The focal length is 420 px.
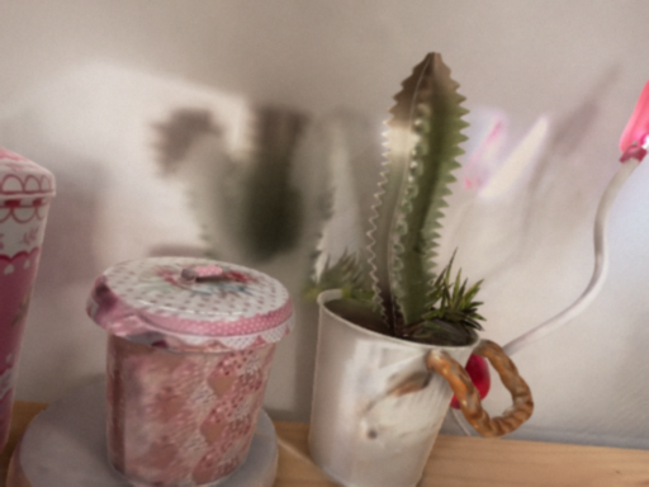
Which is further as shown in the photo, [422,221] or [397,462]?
[397,462]

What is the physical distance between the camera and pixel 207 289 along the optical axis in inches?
9.13

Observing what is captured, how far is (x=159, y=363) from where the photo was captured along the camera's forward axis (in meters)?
0.206

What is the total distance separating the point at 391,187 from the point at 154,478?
0.208 metres

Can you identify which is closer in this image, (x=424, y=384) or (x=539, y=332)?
(x=424, y=384)

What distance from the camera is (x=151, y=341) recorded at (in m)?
0.197

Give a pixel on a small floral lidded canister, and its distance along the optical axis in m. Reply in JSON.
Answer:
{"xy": [152, 289], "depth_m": 0.219}

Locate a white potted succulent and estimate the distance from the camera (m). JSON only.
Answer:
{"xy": [373, 424], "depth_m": 0.269}

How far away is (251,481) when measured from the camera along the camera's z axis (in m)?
0.245

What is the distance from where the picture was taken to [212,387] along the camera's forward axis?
214 millimetres

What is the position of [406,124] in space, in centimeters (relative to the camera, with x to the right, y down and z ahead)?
(4.6, -6.7, 23.6)

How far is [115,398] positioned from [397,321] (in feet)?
0.552

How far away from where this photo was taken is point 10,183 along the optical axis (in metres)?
0.203

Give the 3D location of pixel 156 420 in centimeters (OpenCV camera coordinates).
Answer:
(-8.5, 9.0, 21.2)

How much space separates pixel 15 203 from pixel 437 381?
0.257 meters

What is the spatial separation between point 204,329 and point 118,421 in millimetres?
76

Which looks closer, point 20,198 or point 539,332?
point 20,198

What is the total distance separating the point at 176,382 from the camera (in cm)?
20.8

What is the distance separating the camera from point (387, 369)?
0.259 m
